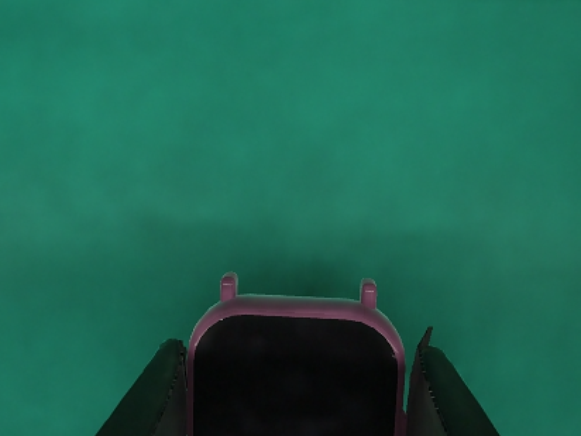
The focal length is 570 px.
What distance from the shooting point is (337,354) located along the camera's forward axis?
95mm

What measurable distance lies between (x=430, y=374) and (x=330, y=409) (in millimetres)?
18

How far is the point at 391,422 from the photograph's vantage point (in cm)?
9.6

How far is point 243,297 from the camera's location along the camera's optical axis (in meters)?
0.099

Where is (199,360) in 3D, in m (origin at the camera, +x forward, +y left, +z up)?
(0.096, 0.015, -0.024)

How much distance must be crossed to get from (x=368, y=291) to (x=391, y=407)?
0.019 metres

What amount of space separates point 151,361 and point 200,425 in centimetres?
1.5

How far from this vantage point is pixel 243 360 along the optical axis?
96 millimetres

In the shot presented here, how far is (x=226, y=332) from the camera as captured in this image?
0.095 m

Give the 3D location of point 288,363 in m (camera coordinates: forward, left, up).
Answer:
(0.095, 0.000, -0.024)

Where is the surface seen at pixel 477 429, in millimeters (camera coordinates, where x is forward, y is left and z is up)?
(80, -26, -29)

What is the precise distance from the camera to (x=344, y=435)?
97 millimetres

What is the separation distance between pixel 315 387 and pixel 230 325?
1.8 centimetres

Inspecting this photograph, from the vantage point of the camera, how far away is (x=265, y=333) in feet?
0.311

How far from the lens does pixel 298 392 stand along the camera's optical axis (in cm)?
9.6

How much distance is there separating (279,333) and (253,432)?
0.060ft

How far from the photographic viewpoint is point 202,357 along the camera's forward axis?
9.6 cm

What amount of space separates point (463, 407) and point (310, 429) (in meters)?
0.027
